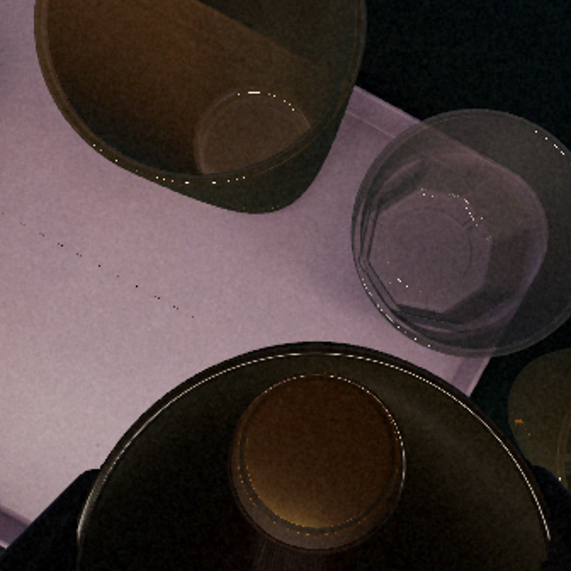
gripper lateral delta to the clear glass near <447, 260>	Right by 0.062 m.
